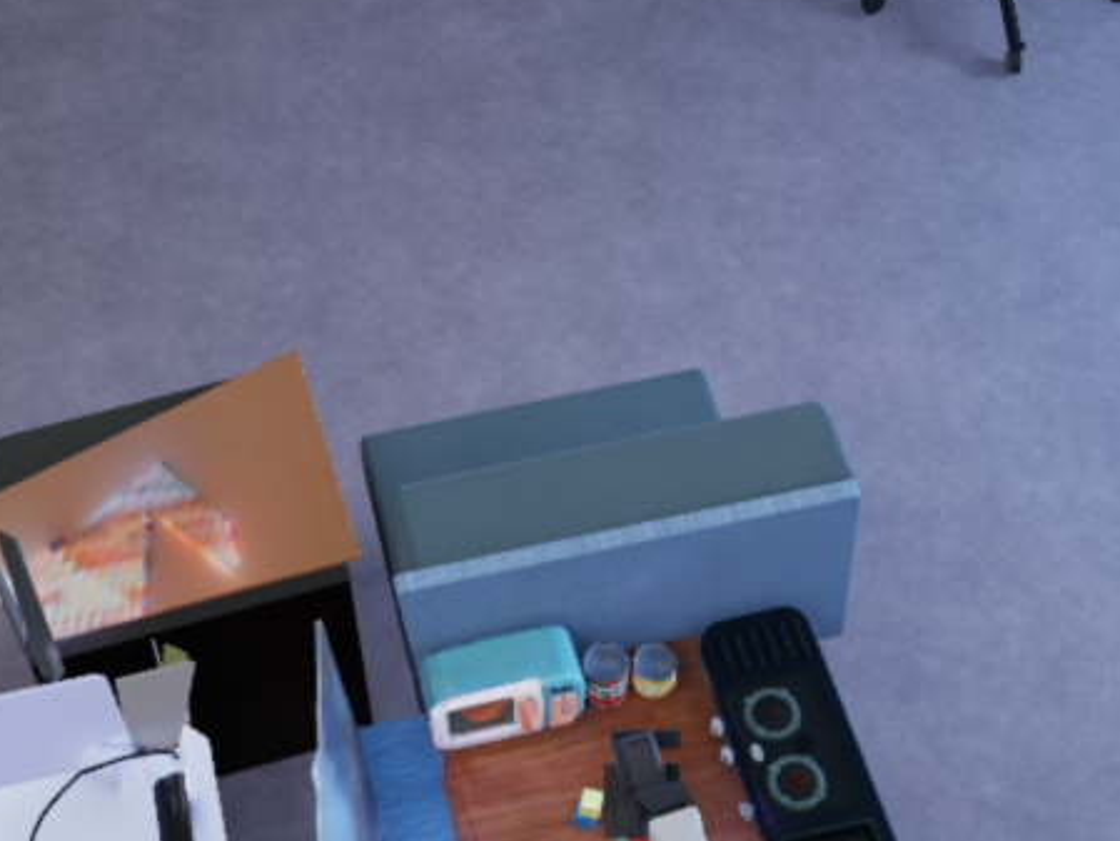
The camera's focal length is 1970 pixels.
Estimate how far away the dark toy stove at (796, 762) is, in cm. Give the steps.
True span ≈ 18.5 cm
Opposite edges: (738, 782), (857, 742)
Apparent span = √((857 − 738)² + (782 − 742)²) = 126 px
Distance from the camera = focal length × true span ÷ apparent span = 1970 × 18.5 ÷ 126 = 289.2 cm
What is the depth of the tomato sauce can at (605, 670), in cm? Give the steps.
True span ≈ 9.4 cm
Opposite edges: (603, 644), (608, 706)
Apparent span = √((608 − 603)² + (706 − 644)²) = 62 px
Distance from the camera = focal length × true span ÷ apparent span = 1970 × 9.4 ÷ 62 = 298.7 cm
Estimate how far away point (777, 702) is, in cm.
291.4
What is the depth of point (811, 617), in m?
3.075
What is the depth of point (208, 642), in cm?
325.9
